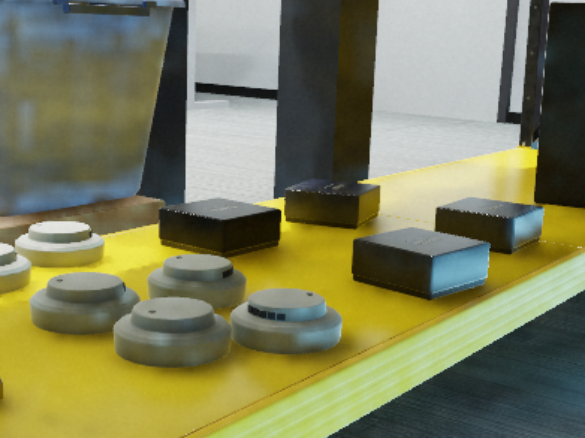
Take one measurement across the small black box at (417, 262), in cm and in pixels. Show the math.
Real size ≈ 14.6 cm
Edges: (353, 250), (486, 276)
Apparent size = √((486 - 353)² + (276 - 250)²) = 136 px
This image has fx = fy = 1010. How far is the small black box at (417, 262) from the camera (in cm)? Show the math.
Depth = focal length · real size / apparent size = 1010 · 14.6 / 136 = 108.4 cm
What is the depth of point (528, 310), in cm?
113.9
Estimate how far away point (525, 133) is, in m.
2.304
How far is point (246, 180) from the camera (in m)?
3.144
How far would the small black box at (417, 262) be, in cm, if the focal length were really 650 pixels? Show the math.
Depth = focal length · real size / apparent size = 650 · 14.6 / 136 = 69.8 cm
